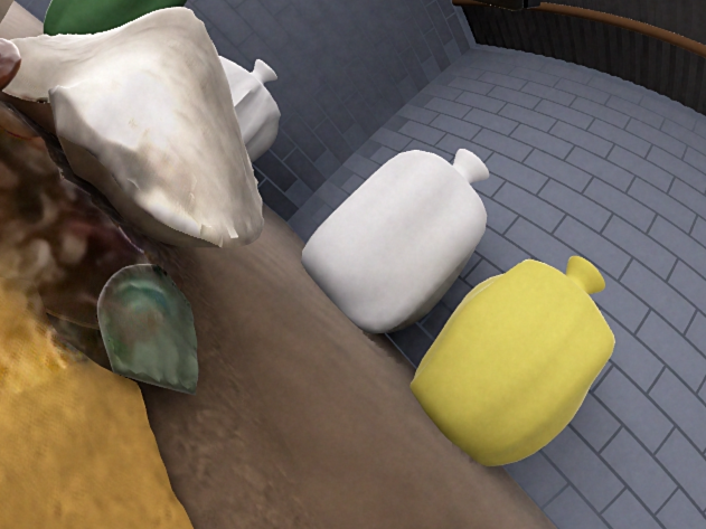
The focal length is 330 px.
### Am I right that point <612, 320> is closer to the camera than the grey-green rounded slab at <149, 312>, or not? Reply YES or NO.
NO

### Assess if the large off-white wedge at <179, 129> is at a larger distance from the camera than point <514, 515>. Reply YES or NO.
NO

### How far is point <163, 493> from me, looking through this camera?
13.4 cm

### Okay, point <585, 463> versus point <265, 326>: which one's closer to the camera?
point <265, 326>

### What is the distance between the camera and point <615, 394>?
99.1 cm

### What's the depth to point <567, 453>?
98.9 cm

